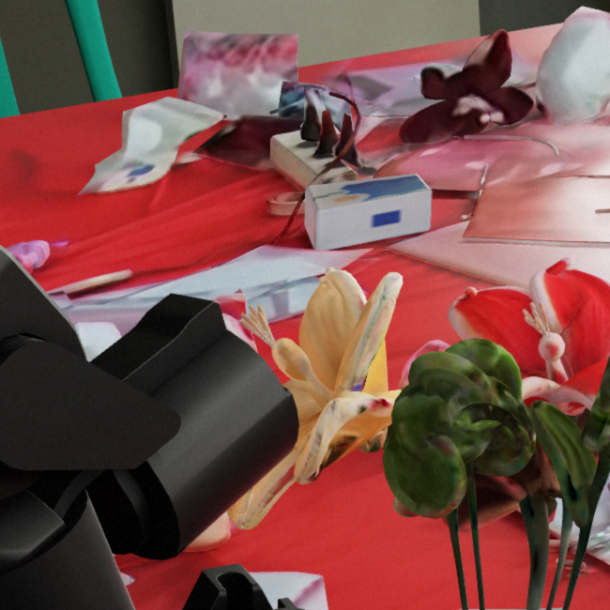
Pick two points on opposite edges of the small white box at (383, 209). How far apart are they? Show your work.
True size ≈ 11.3 cm
Edge pixels: (305, 219), (431, 204)
Size in the image = √((431 - 305)² + (219 - 204)²) = 127 px
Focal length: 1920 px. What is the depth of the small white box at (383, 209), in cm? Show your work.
Distance = focal length × true size / size in the image = 1920 × 11.3 / 127 = 170.8 cm
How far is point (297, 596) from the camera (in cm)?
98.3
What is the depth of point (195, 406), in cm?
59.1
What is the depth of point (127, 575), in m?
1.091
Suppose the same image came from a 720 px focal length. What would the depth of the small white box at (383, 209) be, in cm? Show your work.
Distance = focal length × true size / size in the image = 720 × 11.3 / 127 = 64.1 cm
